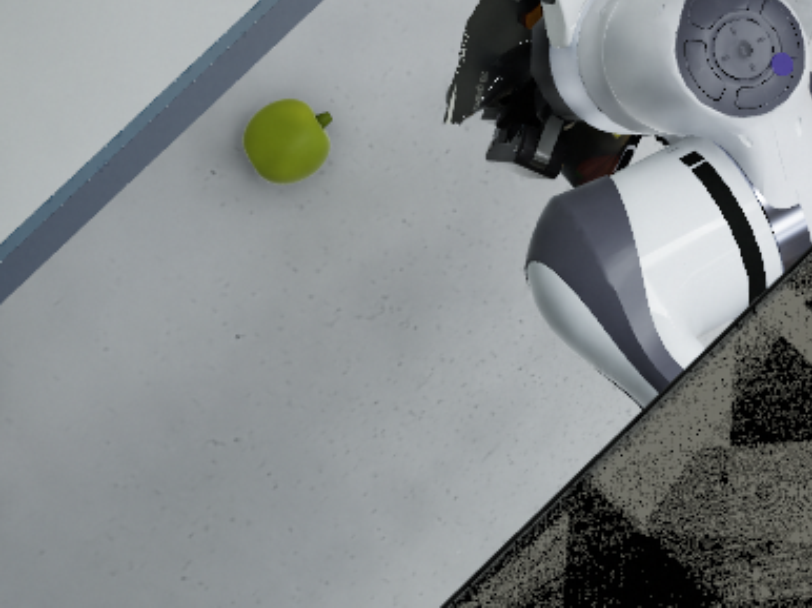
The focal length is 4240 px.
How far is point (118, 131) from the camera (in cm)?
235.1
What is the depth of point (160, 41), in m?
2.365
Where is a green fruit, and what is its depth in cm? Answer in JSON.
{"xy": [285, 125], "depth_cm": 297.3}
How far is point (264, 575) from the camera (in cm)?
293.5
